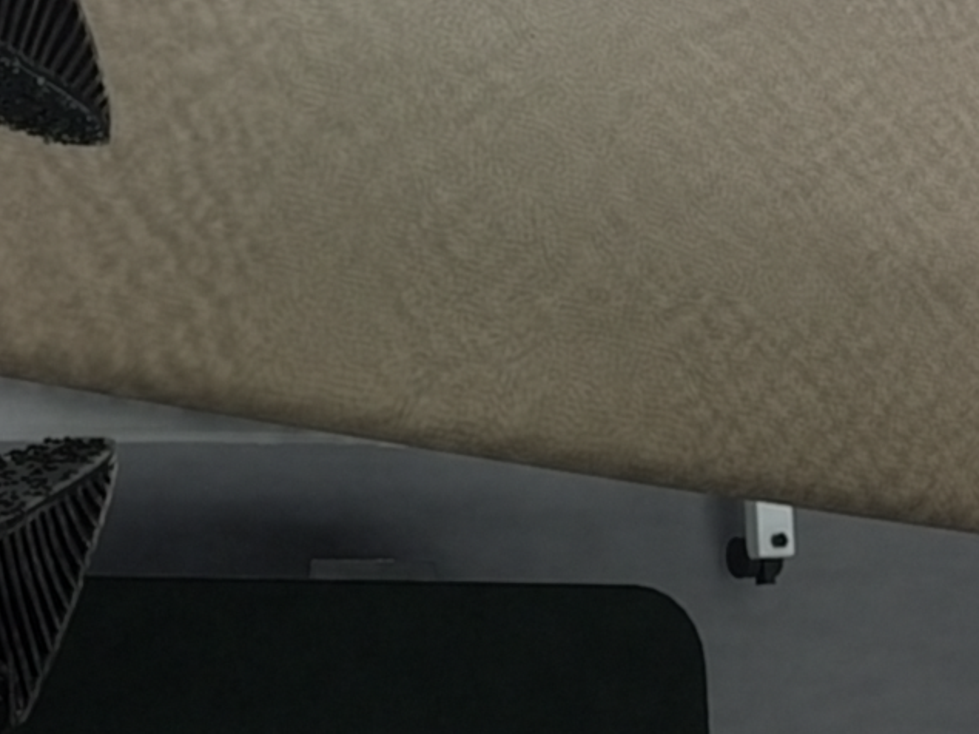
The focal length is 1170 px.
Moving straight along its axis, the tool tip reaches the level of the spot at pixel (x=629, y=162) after 5 in.
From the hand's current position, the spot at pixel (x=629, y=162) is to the right.
